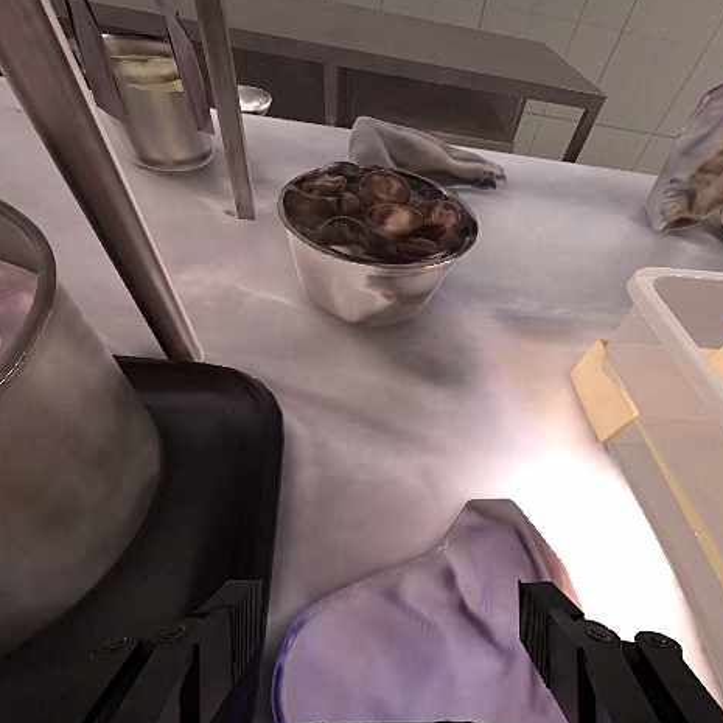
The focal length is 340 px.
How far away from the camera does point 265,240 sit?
44.5 cm

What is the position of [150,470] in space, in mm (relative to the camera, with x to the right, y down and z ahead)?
(-118, 66, 202)

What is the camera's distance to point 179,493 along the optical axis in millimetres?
227

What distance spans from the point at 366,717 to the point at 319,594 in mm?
64

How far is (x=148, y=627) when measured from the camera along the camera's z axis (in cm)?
17.6

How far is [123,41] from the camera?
0.536 meters

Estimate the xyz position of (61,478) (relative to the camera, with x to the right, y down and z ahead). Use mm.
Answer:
(-111, 47, 137)

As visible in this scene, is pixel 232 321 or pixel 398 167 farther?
pixel 398 167

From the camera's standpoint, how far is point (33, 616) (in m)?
0.152

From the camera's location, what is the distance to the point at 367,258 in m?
0.279

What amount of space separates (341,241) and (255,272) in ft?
0.503

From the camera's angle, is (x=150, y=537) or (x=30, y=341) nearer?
(x=30, y=341)

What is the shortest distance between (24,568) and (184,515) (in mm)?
87

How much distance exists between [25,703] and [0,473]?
140 mm

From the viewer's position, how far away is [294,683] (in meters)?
0.155

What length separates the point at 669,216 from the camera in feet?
1.724

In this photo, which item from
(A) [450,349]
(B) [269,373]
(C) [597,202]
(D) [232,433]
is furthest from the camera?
(C) [597,202]
